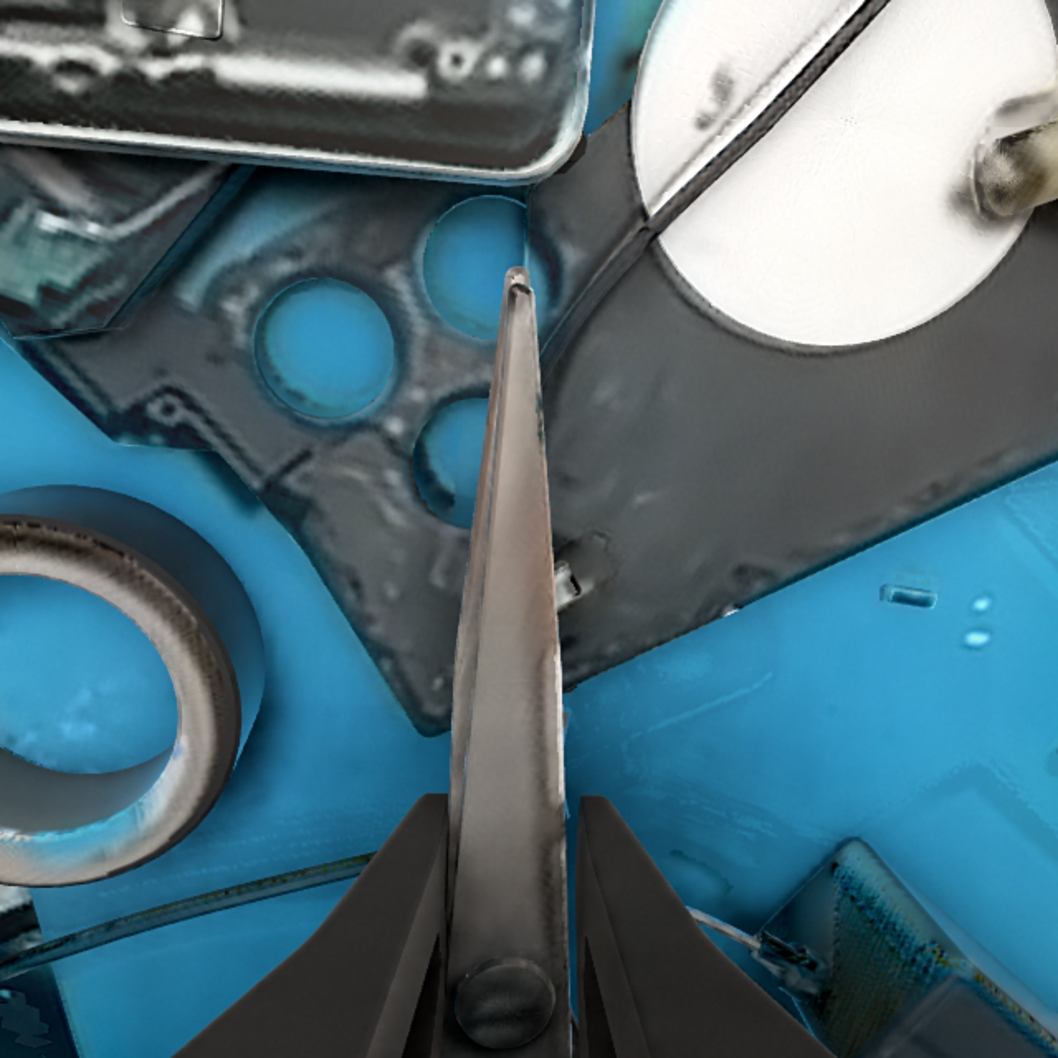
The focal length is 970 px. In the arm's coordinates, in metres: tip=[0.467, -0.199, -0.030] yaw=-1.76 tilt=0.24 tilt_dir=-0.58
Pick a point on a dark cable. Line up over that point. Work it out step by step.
Dark cable: pixel (138, 919)
Where the gripper would land: (493, 704)
Offset right in the picture ≈ -0.052 m
Offset up in the picture ≈ -0.030 m
Picture right, in the arm's axes = (cos(yaw), sin(yaw)) = (cos(-1.76), sin(-1.76)) = (-0.188, -0.982)
Picture up, in the arm's axes = (-sin(yaw), cos(yaw)) = (0.982, -0.188)
Move = offset right × picture right + offset up × picture up = -0.052 × (-0.188, -0.982) + (-0.030) × (0.982, -0.188) = (-0.020, 0.057) m
Target = tip + move = (0.467, -0.199) + (-0.020, 0.057) = (0.447, -0.142) m
Length of the move = √((-0.020)² + 0.057²) = 0.060 m
Lined up before the move (within 0.02 m)? 0.060 ≥ 0.02, so no
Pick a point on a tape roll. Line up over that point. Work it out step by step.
Tape roll: pixel (75, 549)
Where the gripper would land: (493, 704)
Offset right in the picture ≈ -0.052 m
Offset up in the picture ≈ 0.030 m
Picture right, in the arm's axes = (cos(yaw), sin(yaw)) = (cos(-1.76), sin(-1.76)) = (-0.188, -0.982)
Picture up, in the arm's axes = (-sin(yaw), cos(yaw)) = (0.982, -0.188)
Move = offset right × picture right + offset up × picture up = -0.052 × (-0.188, -0.982) + 0.030 × (0.982, -0.188) = (0.039, 0.045) m
Target = tip + move = (0.467, -0.199) + (0.039, 0.045) = (0.506, -0.154) m
Length of the move = √(0.039² + 0.045²) = 0.060 m
Lined up before the move (within 0.02 m)? 0.060 ≥ 0.02, so no
